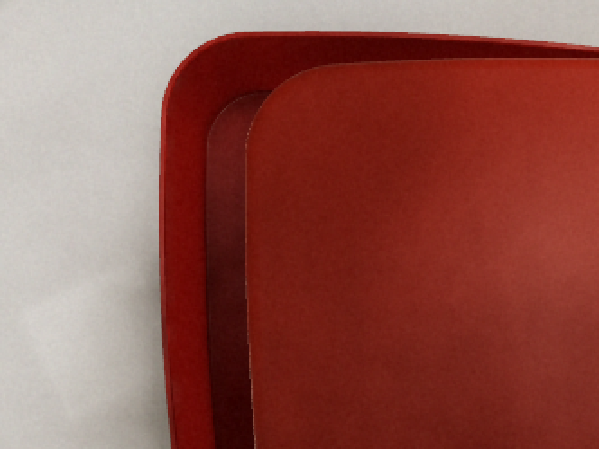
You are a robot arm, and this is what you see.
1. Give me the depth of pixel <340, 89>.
0.147m
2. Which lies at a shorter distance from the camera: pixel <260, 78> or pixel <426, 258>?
pixel <426, 258>
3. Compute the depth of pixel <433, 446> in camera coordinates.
0.131m
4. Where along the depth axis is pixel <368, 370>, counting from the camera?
0.136m
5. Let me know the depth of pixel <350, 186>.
0.143m
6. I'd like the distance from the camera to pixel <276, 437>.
0.138m
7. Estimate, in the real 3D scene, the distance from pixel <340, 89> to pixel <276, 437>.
0.088m
